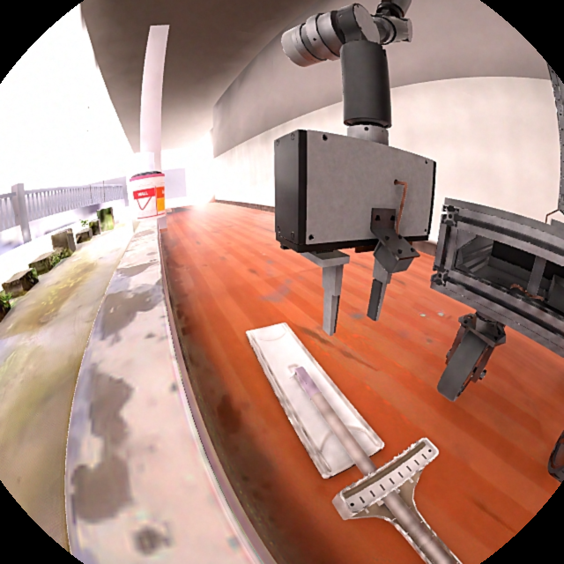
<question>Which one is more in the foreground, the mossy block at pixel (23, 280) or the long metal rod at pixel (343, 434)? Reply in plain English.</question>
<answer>Between the mossy block at pixel (23, 280) and the long metal rod at pixel (343, 434), the one that comes first in depth is the long metal rod.</answer>
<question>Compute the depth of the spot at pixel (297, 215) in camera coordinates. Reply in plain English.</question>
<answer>The camera sees the spot at pixel (297, 215) at a depth of 5.9 inches.</answer>
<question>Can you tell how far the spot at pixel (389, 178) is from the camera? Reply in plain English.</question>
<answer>The camera depth at the spot at pixel (389, 178) is 6.4 inches.</answer>
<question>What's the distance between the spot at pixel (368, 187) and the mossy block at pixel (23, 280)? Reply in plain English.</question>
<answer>A straight line from the spot at pixel (368, 187) to the mossy block at pixel (23, 280) would be 69.5 inches long.</answer>
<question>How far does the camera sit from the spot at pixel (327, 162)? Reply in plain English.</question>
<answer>The estimated depth of the spot at pixel (327, 162) from the camera is 5.5 inches.</answer>
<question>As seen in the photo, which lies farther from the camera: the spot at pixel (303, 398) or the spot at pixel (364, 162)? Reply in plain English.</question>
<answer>Given the spot at pixel (303, 398) and the spot at pixel (364, 162), the farther one from the lens is the spot at pixel (303, 398).</answer>
